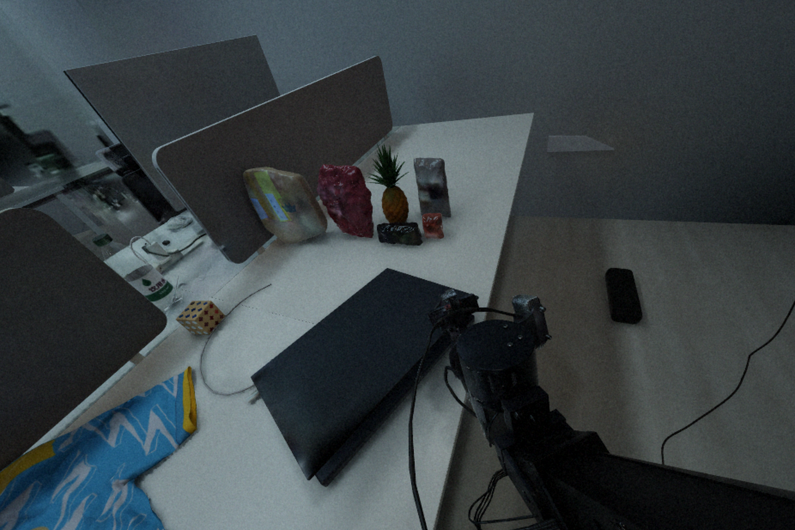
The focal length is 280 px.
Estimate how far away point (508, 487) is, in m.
0.929
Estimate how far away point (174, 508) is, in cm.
39.8
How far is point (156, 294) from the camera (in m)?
0.702
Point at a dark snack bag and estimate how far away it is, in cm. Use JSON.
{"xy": [411, 237], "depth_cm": 71.6}
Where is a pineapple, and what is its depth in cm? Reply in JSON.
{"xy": [394, 193], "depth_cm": 74.1}
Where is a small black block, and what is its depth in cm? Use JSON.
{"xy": [626, 290], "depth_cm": 131.0}
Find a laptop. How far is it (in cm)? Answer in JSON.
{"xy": [371, 374], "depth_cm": 41.6}
